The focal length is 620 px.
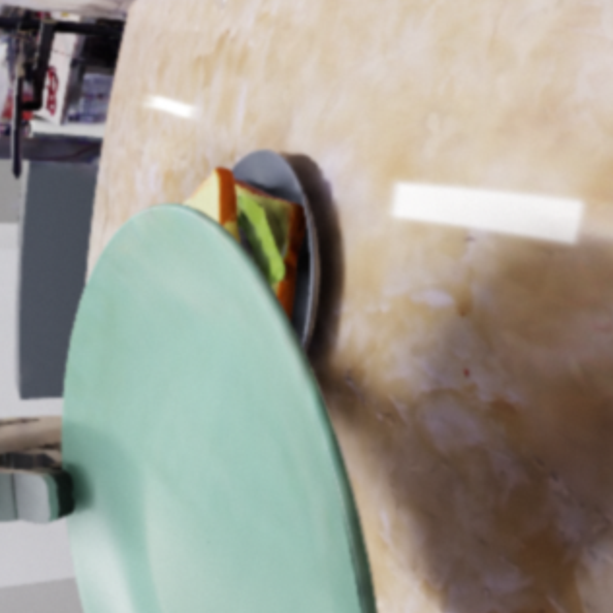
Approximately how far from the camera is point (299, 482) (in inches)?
4.84

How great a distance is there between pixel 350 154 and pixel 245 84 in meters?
0.182

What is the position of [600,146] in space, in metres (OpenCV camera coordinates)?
(0.104, -0.061, 0.205)

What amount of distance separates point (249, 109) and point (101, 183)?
57.9 centimetres

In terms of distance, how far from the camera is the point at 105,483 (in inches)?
8.37

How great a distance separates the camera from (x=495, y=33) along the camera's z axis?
0.252m

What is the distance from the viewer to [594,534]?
0.198 m

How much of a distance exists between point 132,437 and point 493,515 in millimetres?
150

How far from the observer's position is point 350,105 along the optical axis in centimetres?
35.0

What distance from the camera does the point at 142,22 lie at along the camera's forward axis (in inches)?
32.90

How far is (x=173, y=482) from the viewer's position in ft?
0.577

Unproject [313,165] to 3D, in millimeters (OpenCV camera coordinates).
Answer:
(3, -87, 383)

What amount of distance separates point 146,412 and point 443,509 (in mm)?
150

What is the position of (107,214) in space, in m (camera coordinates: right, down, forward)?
(-0.303, -0.144, 0.914)

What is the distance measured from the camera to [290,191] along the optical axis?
0.390 m

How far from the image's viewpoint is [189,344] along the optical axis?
6.54 inches
